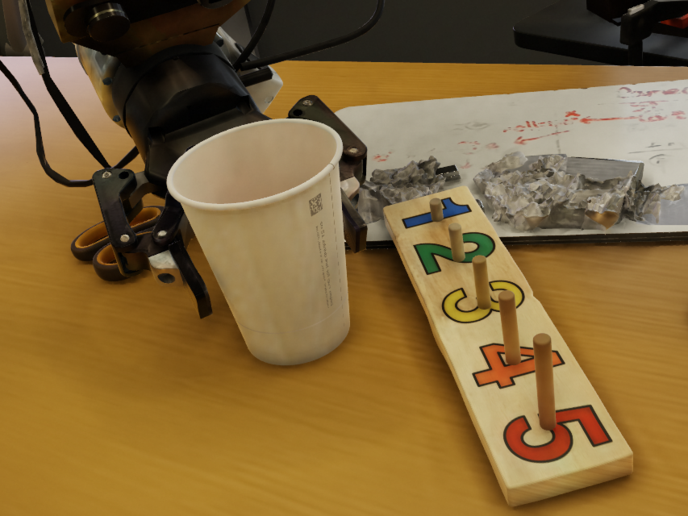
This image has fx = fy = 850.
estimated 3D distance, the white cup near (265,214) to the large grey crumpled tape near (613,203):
0.201 meters
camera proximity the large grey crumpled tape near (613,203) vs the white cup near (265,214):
The white cup
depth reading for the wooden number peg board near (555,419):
0.359 meters
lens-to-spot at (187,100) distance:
0.477 meters
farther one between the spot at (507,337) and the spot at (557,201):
The spot at (557,201)
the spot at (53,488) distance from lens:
0.404 meters
